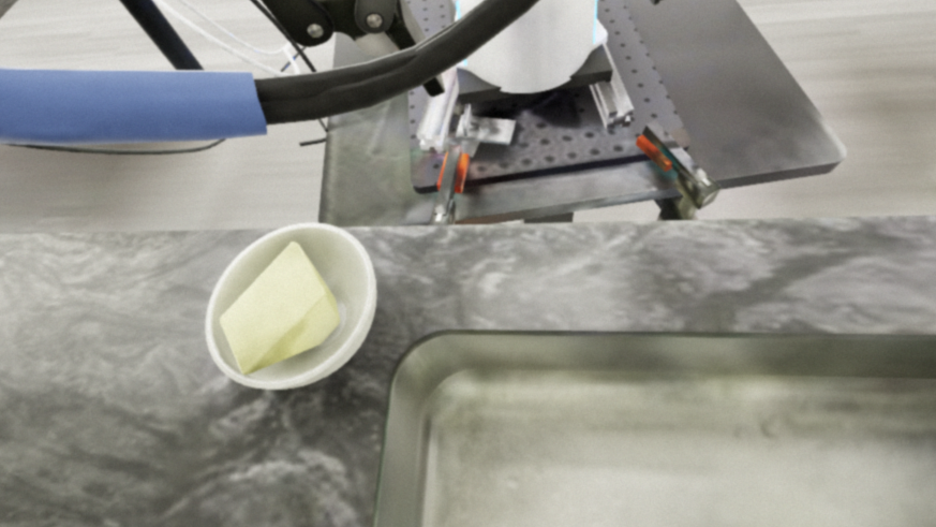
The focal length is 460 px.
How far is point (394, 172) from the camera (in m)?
0.54
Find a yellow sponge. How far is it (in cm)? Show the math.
Position in the image: (255, 328)
Endpoints: (253, 282), (300, 352)
Apparent span = √((300 − 253)² + (352 − 282)²) = 84 px
True span ≈ 5.7 cm
Distance from the camera = focal length × true span / apparent span = 460 × 5.7 / 84 = 31.2 cm
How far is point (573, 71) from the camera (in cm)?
50.7
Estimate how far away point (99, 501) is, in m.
0.30
